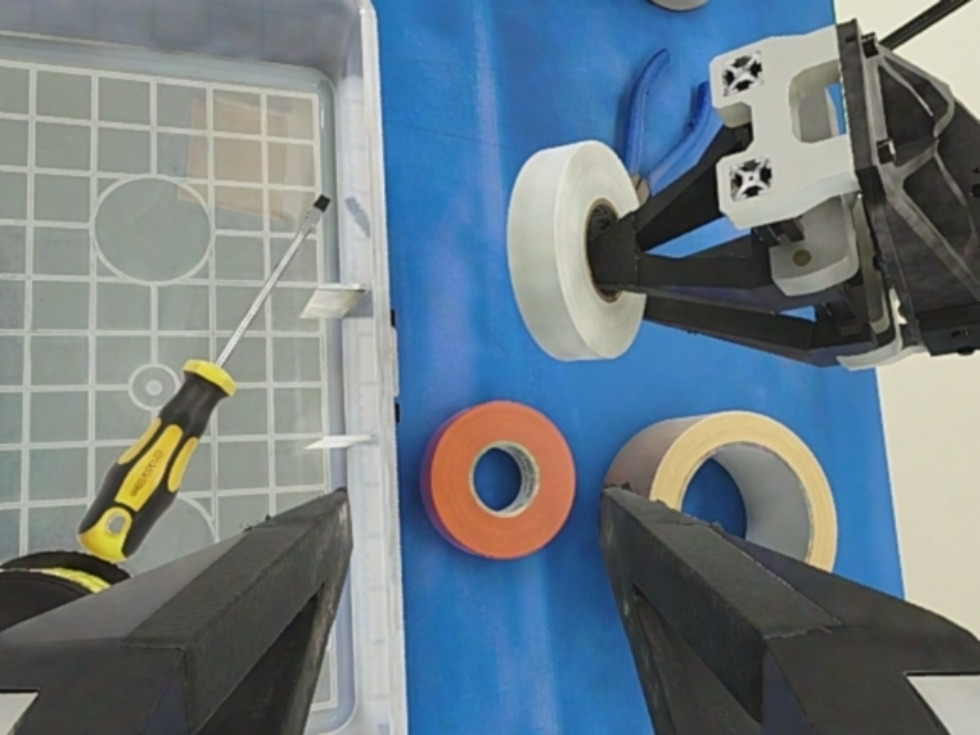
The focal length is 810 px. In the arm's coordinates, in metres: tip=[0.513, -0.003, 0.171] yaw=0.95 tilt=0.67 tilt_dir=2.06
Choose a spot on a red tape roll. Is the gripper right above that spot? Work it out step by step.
Red tape roll: pixel (490, 530)
Where the gripper would land: (316, 501)
Gap right in the image ≈ 0.078 m
Gap up in the image ≈ -0.015 m
Image right, in the arm's axes = (cos(yaw), sin(yaw)) = (cos(0.95), sin(0.95)) = (0.582, 0.813)
Image up, in the arm's axes = (-sin(yaw), cos(yaw)) = (-0.813, 0.582)
Move = gap right × image right + gap up × image up = 0.078 × (0.582, 0.813) + (-0.015) × (-0.813, 0.582) = (0.058, 0.055) m
Goal = tip + move = (0.513, -0.003) + (0.058, 0.055) = (0.571, 0.052) m
Distance to move = √(0.058² + 0.055²) = 0.080 m
Lined up (within 0.02 m)? 0.080 ≥ 0.02, so no
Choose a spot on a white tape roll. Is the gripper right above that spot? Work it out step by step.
White tape roll: pixel (558, 319)
Where the gripper would land: (316, 501)
Gap right in the image ≈ 0.052 m
Gap up in the image ≈ 0.056 m
Image right, in the arm's axes = (cos(yaw), sin(yaw)) = (cos(0.95), sin(0.95)) = (0.582, 0.813)
Image up, in the arm's axes = (-sin(yaw), cos(yaw)) = (-0.813, 0.582)
Move = gap right × image right + gap up × image up = 0.052 × (0.582, 0.813) + 0.056 × (-0.813, 0.582) = (-0.015, 0.075) m
Goal = tip + move = (0.513, -0.003) + (-0.015, 0.075) = (0.498, 0.072) m
Distance to move = √((-0.015)² + 0.075²) = 0.076 m
Lined up (within 0.02 m)? 0.076 ≥ 0.02, so no
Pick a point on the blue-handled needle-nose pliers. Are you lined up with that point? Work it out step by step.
Blue-handled needle-nose pliers: pixel (674, 155)
Where the gripper would land: (316, 501)
Gap right in the image ≈ 0.197 m
Gap up in the image ≈ 0.191 m
Image right, in the arm's axes = (cos(yaw), sin(yaw)) = (cos(0.95), sin(0.95)) = (0.582, 0.813)
Image up, in the arm's axes = (-sin(yaw), cos(yaw)) = (-0.813, 0.582)
Move = gap right × image right + gap up × image up = 0.197 × (0.582, 0.813) + 0.191 × (-0.813, 0.582) = (-0.041, 0.271) m
Goal = tip + move = (0.513, -0.003) + (-0.041, 0.271) = (0.472, 0.268) m
Distance to move = √((-0.041)² + 0.271²) = 0.274 m
Lined up (within 0.02 m)? 0.274 ≥ 0.02, so no
